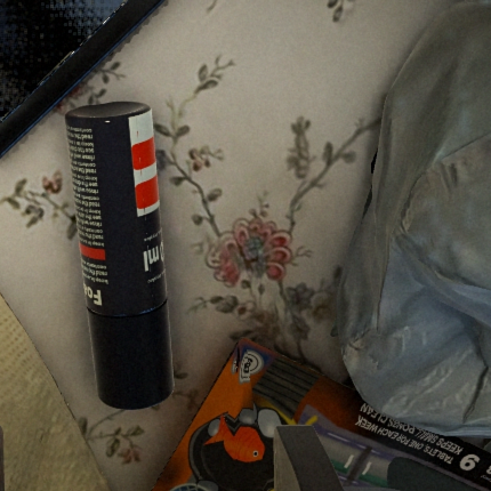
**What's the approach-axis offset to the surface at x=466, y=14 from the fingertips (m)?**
0.194

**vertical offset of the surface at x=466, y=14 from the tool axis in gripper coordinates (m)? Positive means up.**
0.107

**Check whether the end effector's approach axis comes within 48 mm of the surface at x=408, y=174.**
no

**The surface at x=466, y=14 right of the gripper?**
yes

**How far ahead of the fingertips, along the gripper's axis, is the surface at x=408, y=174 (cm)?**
16.9

